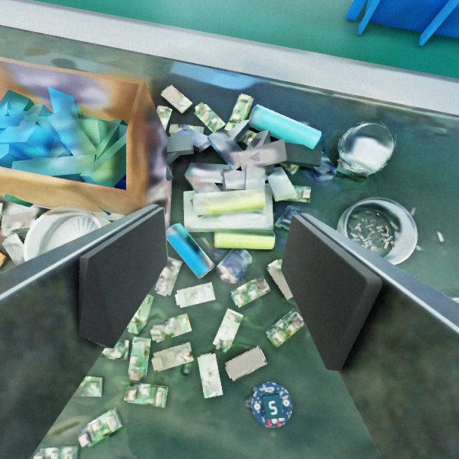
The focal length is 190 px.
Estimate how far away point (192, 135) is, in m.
0.179
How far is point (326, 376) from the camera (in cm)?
15.2
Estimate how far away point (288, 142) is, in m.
0.176
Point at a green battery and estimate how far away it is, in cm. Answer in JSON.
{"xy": [264, 235], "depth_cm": 15.5}
